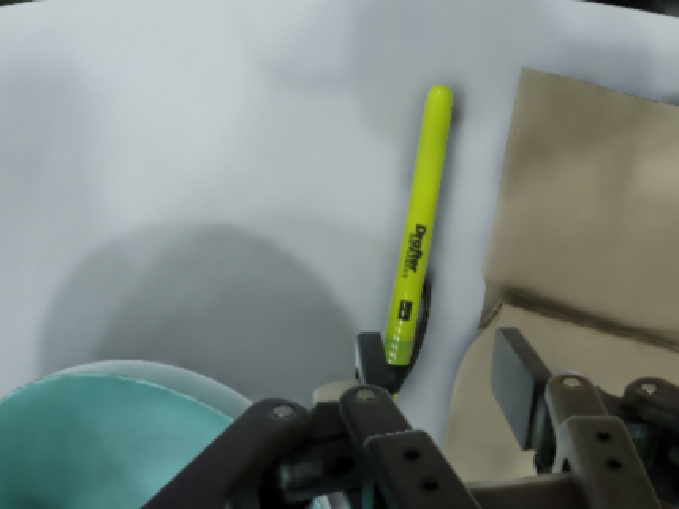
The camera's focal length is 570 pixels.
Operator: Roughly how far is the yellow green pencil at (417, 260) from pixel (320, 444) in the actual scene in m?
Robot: 0.134m.
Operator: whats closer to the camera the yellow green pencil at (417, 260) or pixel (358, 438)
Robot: Pixel (358, 438).
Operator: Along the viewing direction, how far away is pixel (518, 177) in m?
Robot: 0.242m.
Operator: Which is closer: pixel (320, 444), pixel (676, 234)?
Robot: Pixel (320, 444).
